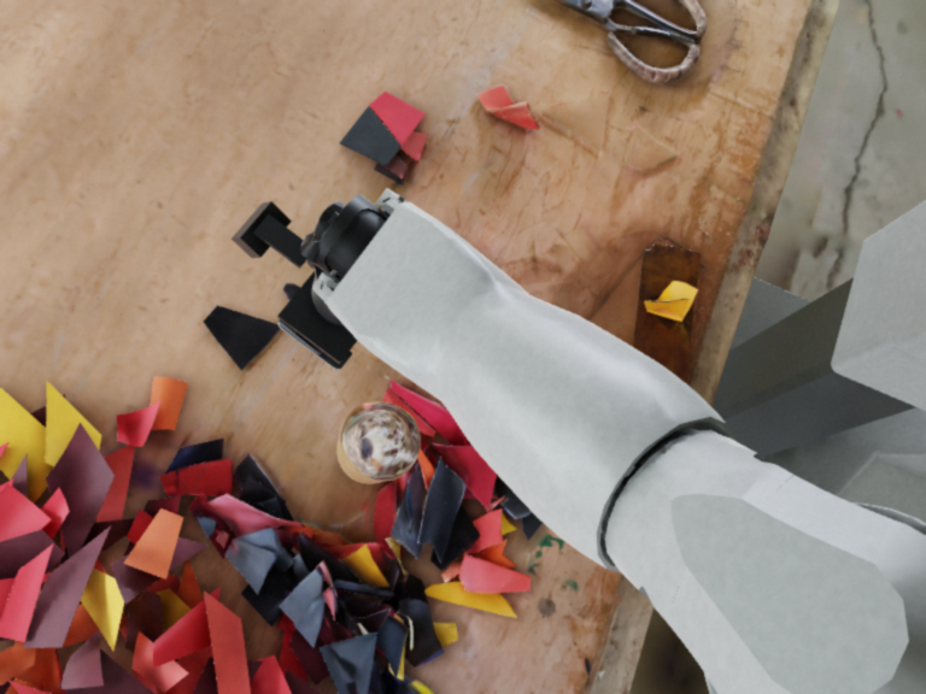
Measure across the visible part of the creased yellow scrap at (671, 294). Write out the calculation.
Real size ≈ 4.3 cm
Edges: (661, 315), (679, 280)
Size in the image = √((679 − 661)² + (315 − 280)²) = 39 px
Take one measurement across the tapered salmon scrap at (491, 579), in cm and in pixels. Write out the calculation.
Real size ≈ 6.6 cm
Edges: (459, 570), (525, 590)
Size in the image = √((525 − 459)² + (590 − 570)²) = 69 px
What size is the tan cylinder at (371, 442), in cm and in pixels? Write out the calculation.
Real size ≈ 7.1 cm
Edges: (337, 442), (420, 442)
Size in the image = 420 − 337 = 83 px
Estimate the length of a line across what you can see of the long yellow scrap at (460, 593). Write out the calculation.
Real size ≈ 7.8 cm
Edges: (430, 586), (512, 606)
Size in the image = √((512 − 430)² + (606 − 586)²) = 84 px
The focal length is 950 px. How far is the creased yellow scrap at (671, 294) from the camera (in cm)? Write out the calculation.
Depth = focal length × real size / size in the image = 950 × 4.3 / 39 = 104.7 cm
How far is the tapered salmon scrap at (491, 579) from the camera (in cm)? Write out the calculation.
Depth = focal length × real size / size in the image = 950 × 6.6 / 69 = 90.9 cm
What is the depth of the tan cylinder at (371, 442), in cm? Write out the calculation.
Depth = focal length × real size / size in the image = 950 × 7.1 / 83 = 81.3 cm
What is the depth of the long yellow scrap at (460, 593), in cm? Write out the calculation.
Depth = focal length × real size / size in the image = 950 × 7.8 / 84 = 88.2 cm
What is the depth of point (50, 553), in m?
0.769
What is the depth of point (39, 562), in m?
0.770
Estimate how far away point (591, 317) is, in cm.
97.5
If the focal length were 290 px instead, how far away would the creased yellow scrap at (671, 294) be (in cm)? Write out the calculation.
Depth = focal length × real size / size in the image = 290 × 4.3 / 39 = 32.0 cm
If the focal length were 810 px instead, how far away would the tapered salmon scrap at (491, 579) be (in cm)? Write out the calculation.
Depth = focal length × real size / size in the image = 810 × 6.6 / 69 = 77.5 cm
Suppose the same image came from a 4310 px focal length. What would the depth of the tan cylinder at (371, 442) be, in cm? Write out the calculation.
Depth = focal length × real size / size in the image = 4310 × 7.1 / 83 = 368.7 cm
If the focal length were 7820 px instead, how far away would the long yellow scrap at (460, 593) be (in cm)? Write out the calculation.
Depth = focal length × real size / size in the image = 7820 × 7.8 / 84 = 726.1 cm
